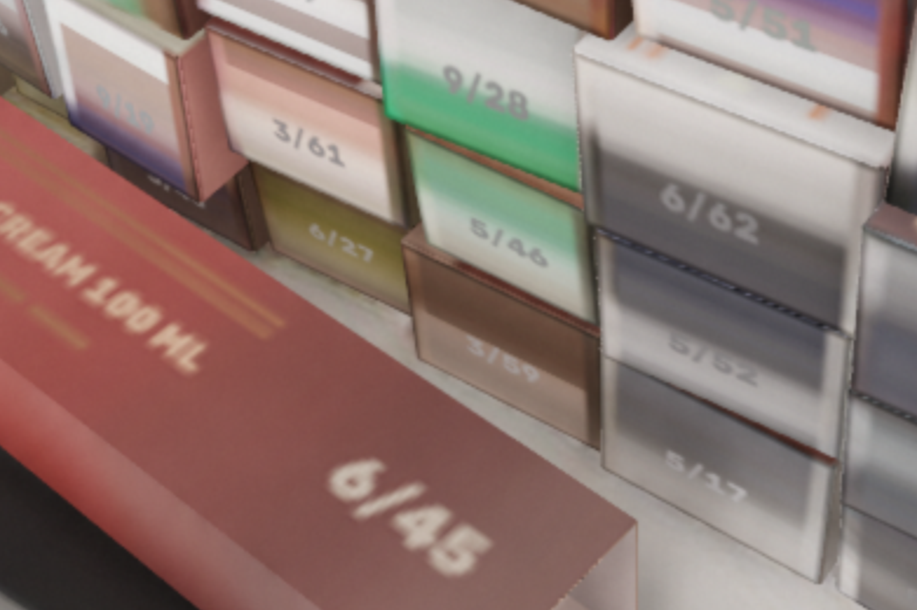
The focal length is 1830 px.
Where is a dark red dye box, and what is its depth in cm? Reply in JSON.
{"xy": [409, 601], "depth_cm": 28.0}
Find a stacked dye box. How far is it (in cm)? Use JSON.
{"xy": [118, 99], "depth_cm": 36.0}
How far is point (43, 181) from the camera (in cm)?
35.3
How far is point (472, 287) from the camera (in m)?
0.334
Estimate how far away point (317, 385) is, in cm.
31.3
